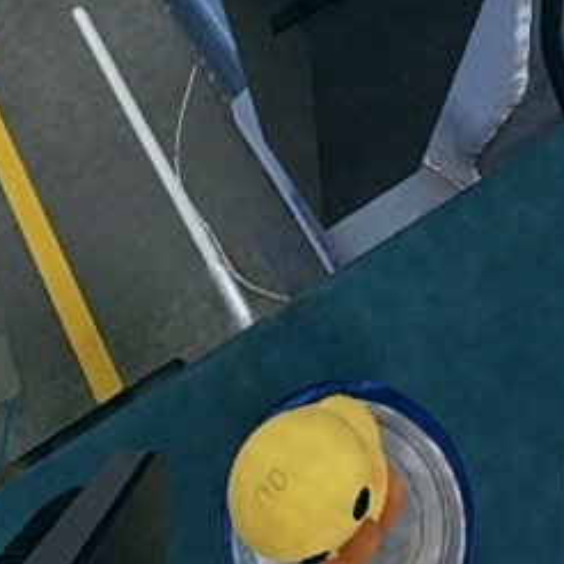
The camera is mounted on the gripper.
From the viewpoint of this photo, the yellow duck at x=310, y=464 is 12.5 centimeters away.
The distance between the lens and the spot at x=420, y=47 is 39.2 centimeters.
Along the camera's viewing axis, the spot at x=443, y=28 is 38.5 centimeters out.
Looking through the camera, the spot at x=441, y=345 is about 27.1 centimeters away.
